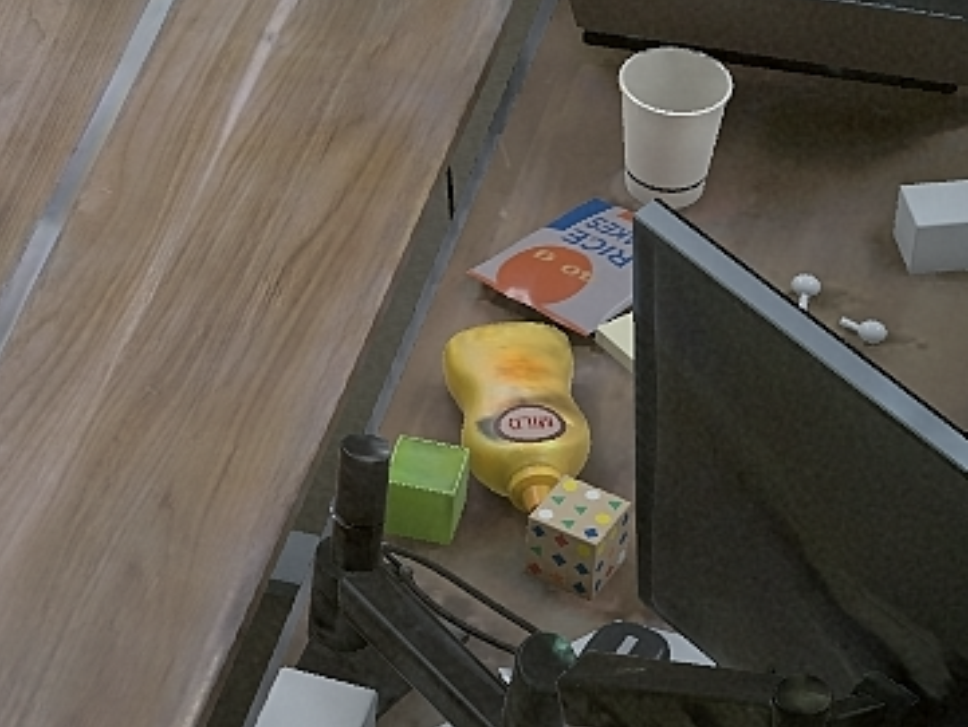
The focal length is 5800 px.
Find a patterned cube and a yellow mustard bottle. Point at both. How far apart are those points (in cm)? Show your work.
Patterned cube: pixel (559, 527), depth ≈ 422.6 cm
Yellow mustard bottle: pixel (494, 363), depth ≈ 437.2 cm
Difference in the image plane ≈ 12.0 cm
Depth difference = 437.2 - 422.6 = 14.6 cm
Total distance = sqrt(difference in the image plane^2 + depth difference^2) = sqrt(12.0^2 + 14.6^2) = 18.9 cm
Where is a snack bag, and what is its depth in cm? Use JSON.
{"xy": [553, 280], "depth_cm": 450.0}
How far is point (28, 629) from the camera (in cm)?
416.5
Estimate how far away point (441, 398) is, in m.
4.42
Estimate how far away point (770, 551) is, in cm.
382.4
